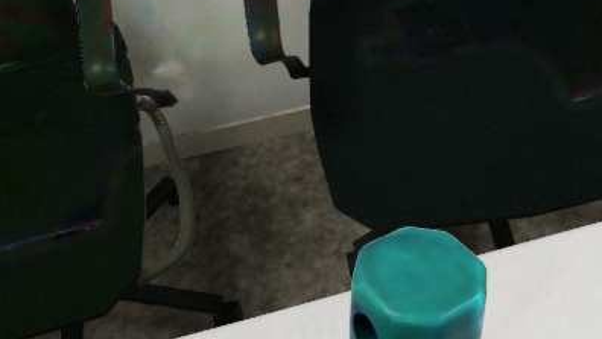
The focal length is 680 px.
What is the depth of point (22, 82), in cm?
113.0
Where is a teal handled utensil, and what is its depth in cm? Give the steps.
Position in the image: (423, 283)
Endpoints: (350, 332), (481, 332)
Span in pixels = 481 - 350 = 131 px
Physical span ~ 2.3 cm
Depth = focal length * physical span / span in pixels = 680 * 2.3 / 131 = 11.9 cm
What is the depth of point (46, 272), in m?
0.884
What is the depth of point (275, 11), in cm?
81.1
